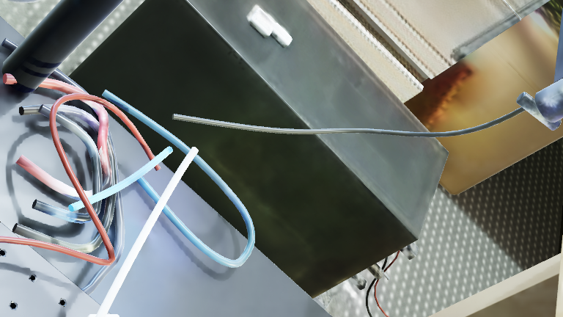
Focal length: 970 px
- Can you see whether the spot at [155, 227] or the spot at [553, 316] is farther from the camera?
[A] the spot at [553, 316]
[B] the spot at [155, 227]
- [A]
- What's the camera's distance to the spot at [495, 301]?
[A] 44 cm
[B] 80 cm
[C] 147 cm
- [C]
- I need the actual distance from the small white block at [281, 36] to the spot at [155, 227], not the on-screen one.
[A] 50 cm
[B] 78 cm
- [B]
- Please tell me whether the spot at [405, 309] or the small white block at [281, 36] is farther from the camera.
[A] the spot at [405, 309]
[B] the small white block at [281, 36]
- [A]
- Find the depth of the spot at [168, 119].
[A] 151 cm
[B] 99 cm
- [A]
